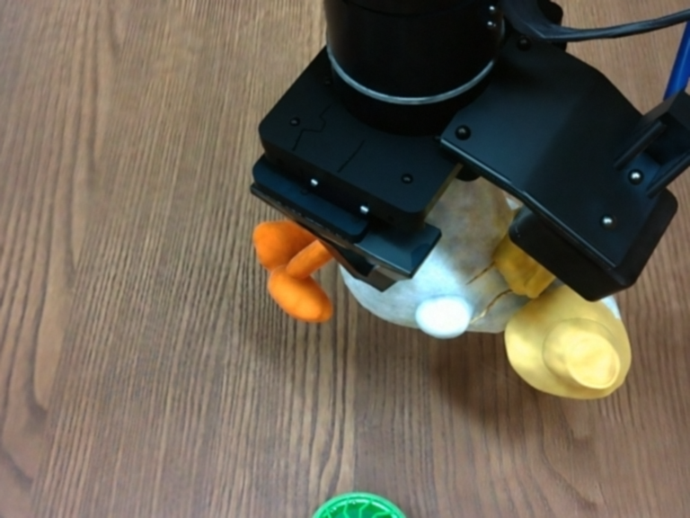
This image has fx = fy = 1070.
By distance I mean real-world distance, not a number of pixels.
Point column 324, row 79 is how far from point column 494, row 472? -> 25.6 centimetres.
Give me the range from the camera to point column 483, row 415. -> 56.0 centimetres.
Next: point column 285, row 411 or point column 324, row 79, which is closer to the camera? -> Point column 324, row 79.
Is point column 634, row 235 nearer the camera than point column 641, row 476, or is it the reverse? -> Point column 634, row 235.
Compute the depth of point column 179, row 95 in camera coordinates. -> 69.3 centimetres.
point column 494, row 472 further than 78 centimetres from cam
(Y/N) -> N.
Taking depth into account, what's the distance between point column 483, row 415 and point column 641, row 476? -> 8.4 centimetres.
